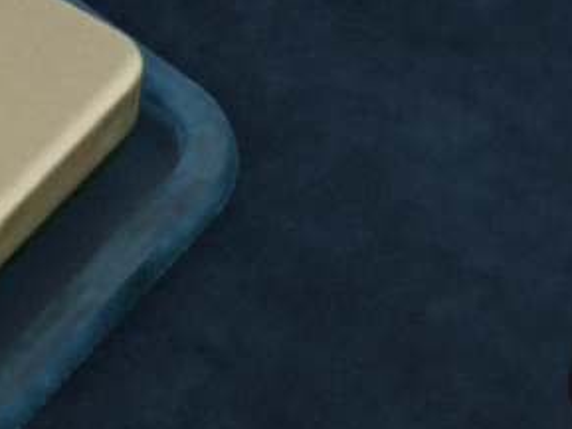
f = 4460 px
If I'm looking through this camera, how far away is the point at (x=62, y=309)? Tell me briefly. It's roughly 0.830 meters from the lens.
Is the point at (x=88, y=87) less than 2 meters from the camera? Yep.
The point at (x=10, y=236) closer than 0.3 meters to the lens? Nope.
